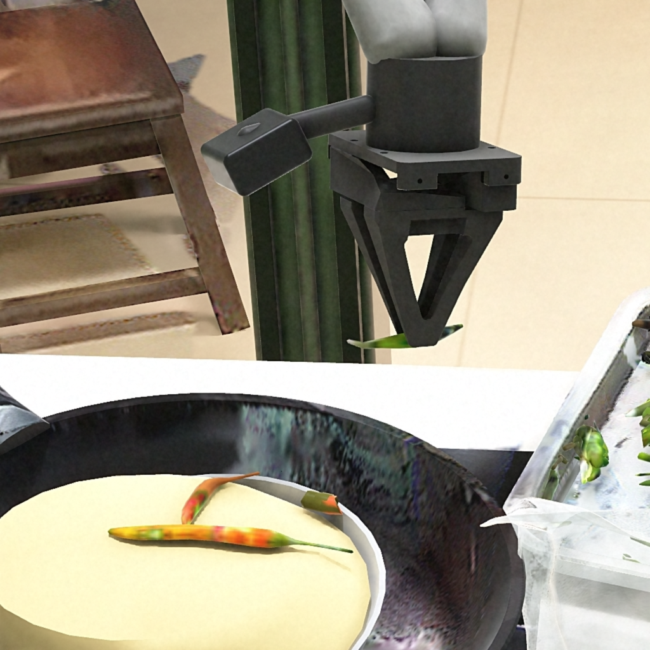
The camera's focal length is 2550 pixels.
Q: From the camera, how far is the green chili near (393, 342)? In metres, please. Digits only.
A: 1.28
Q: From the camera, how far is the small curved chili near (209, 487)? In metres, please. Digits only.
A: 1.24
Q: From the camera, how far is the long chili near (232, 532)? In metres, please. Digits only.
A: 1.20
